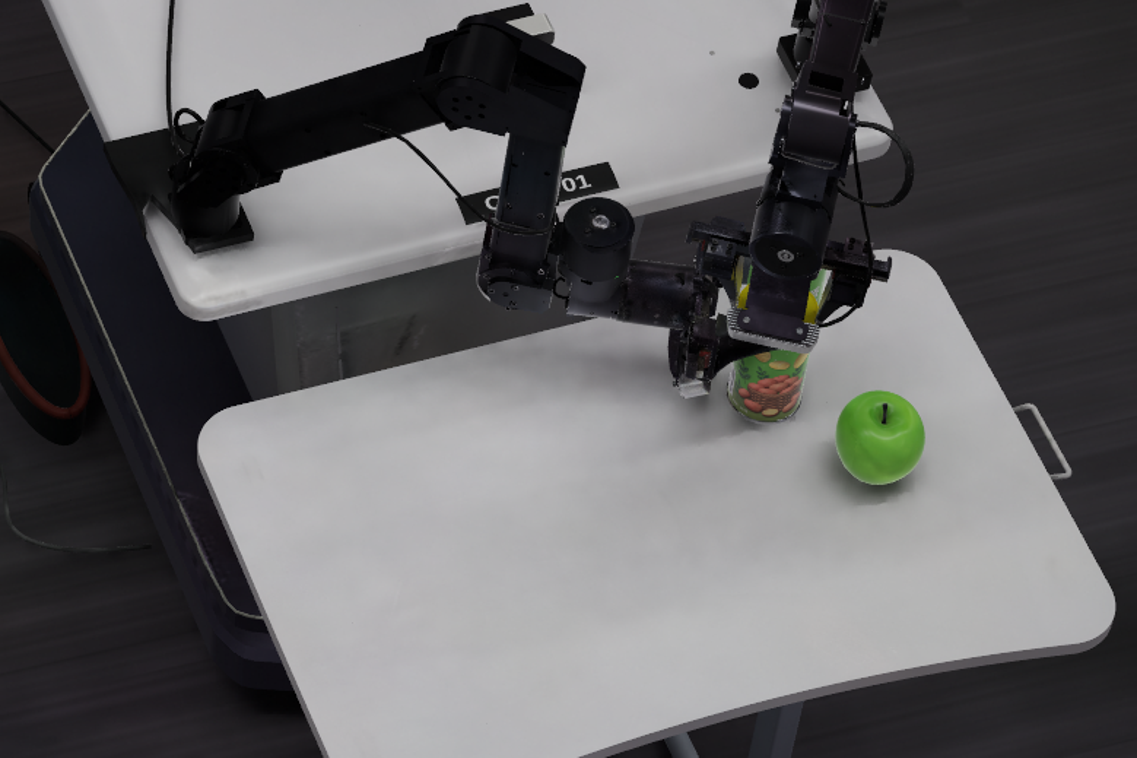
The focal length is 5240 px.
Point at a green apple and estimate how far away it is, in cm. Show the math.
Position in the image: (891, 431)
Edge pixels: (865, 393), (894, 481)
Span in the image = sqrt((894 - 865)^2 + (481 - 393)^2) = 93 px
True span: about 8.2 cm
Depth = focal length * true span / span in the image = 5240 * 8.2 / 93 = 462.0 cm
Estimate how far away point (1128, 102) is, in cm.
587.8
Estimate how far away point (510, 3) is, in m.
4.88
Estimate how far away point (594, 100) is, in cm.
481.2
